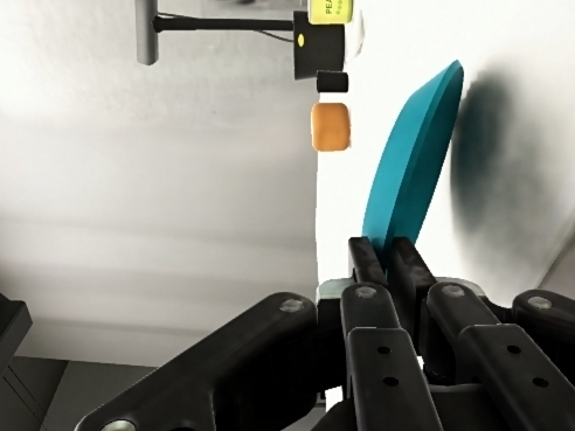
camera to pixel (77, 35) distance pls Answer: Pixel (77, 35) sits 1816 mm from the camera.
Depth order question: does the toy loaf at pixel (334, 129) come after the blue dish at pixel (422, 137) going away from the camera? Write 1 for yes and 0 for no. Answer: 1
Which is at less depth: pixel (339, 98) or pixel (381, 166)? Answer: Between pixel (339, 98) and pixel (381, 166), the one closer to the camera is pixel (381, 166).
